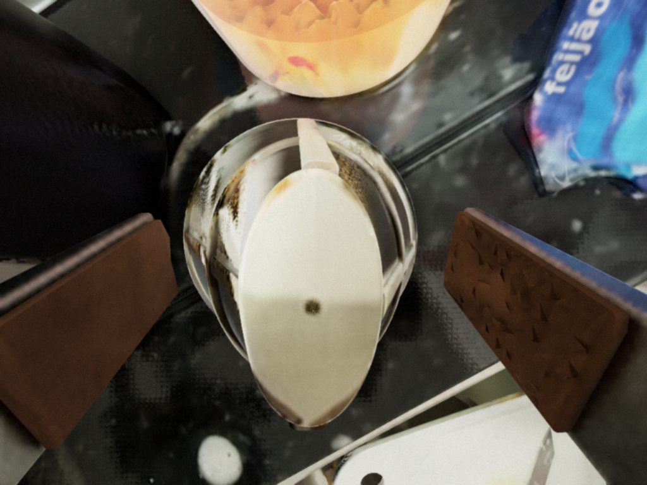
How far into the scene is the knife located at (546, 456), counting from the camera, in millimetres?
258 mm.
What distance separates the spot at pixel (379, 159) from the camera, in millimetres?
140 mm.
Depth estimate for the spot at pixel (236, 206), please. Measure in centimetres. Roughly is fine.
9 cm.
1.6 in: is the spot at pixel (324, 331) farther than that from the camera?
Yes.
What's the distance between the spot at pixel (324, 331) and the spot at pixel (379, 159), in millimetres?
97 mm.
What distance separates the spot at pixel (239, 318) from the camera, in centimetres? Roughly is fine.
9 cm.
